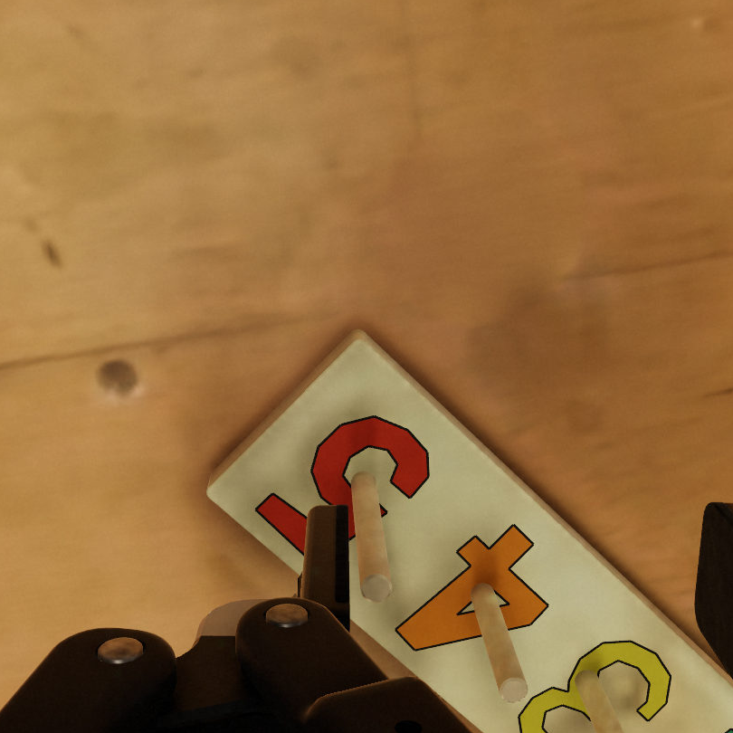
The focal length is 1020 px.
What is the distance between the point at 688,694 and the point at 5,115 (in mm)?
218

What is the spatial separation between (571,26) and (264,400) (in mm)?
112

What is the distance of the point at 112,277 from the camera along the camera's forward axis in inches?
9.37

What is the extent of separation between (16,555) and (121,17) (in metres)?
0.133

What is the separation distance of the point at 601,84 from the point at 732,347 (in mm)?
72

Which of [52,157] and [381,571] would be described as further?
[52,157]

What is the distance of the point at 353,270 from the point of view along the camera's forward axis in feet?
0.789

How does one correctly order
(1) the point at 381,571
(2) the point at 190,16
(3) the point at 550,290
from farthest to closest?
(3) the point at 550,290 > (2) the point at 190,16 > (1) the point at 381,571

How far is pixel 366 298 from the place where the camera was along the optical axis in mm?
242

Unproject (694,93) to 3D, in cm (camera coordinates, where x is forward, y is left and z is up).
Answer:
(23.3, -7.5, 6.2)

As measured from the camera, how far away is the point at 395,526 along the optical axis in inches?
9.68

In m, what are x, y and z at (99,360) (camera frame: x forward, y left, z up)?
(0.243, 0.064, 0.001)

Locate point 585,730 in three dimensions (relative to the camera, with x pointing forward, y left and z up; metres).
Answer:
(0.264, -0.057, -0.094)

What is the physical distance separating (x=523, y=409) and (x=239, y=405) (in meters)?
0.070

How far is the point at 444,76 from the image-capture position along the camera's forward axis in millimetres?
229

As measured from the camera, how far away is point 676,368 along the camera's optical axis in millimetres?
251

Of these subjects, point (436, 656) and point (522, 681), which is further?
point (436, 656)

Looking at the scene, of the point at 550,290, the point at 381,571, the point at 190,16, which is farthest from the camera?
the point at 550,290

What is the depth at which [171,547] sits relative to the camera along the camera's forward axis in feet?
0.844

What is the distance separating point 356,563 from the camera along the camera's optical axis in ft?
0.814

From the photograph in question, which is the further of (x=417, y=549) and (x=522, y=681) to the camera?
(x=417, y=549)

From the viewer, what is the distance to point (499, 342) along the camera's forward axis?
24.7 centimetres
